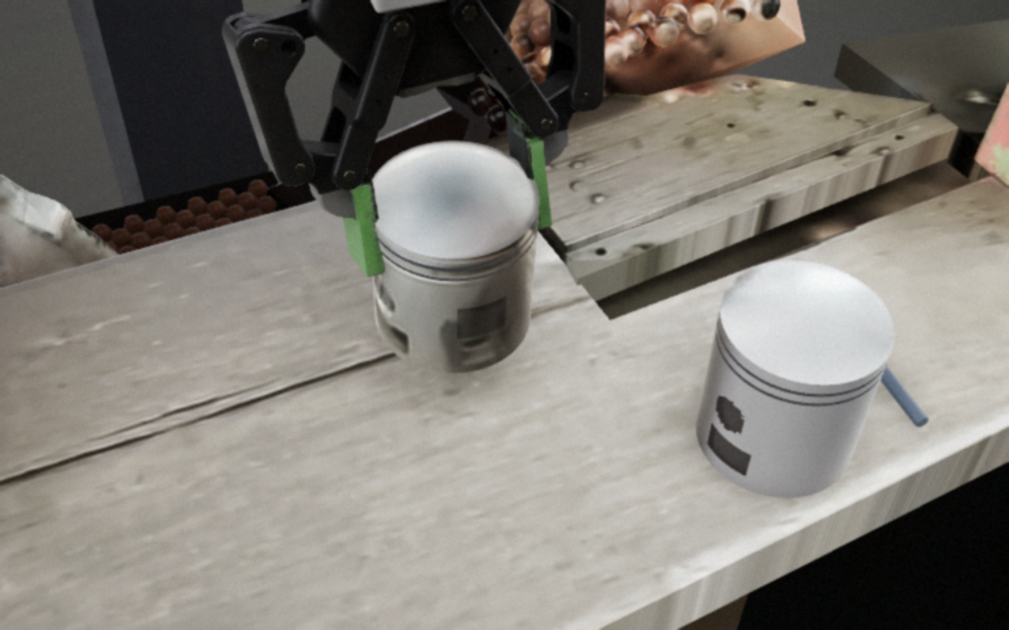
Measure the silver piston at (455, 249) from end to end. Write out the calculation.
True size ~ 9.5 cm
Edge pixels: (455, 140), (457, 372)
Apparent size = sqrt((457 - 455)**2 + (372 - 140)**2) = 232 px
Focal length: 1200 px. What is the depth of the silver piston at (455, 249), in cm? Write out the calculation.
Depth = focal length * true size / apparent size = 1200 * 9.5 / 232 = 49.1 cm
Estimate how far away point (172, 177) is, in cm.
123.4
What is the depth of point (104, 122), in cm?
128.4
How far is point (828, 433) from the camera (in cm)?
48.0
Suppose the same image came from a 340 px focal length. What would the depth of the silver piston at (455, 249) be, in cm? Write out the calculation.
Depth = focal length * true size / apparent size = 340 * 9.5 / 232 = 13.9 cm
